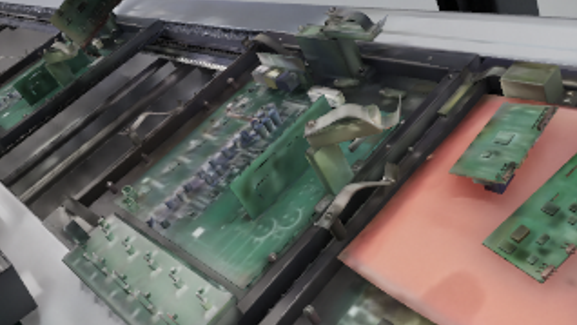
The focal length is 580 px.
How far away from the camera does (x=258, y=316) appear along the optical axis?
354mm

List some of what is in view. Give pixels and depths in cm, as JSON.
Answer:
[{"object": "short green board", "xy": [510, 149], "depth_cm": 31.1}, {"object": "green strip board", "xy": [127, 285], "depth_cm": 37.2}]

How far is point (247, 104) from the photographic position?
0.560 m

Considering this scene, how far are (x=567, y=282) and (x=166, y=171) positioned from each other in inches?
14.24

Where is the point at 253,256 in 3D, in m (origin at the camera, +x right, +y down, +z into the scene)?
(-0.023, 0.064, 0.398)

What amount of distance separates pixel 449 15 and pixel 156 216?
0.301 meters

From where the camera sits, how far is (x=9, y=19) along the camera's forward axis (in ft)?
4.943

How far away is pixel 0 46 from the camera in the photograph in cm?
162.8

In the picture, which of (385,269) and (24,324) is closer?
(385,269)

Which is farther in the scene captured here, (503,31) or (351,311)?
(503,31)

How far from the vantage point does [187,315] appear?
338mm

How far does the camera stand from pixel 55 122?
103.6 cm

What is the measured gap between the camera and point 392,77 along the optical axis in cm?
48.9

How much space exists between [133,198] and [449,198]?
294 mm

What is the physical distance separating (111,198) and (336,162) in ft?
0.820

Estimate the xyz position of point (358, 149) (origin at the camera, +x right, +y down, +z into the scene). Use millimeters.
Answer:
(52, -10, 434)

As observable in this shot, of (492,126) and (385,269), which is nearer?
(385,269)

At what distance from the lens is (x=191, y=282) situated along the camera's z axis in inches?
14.07
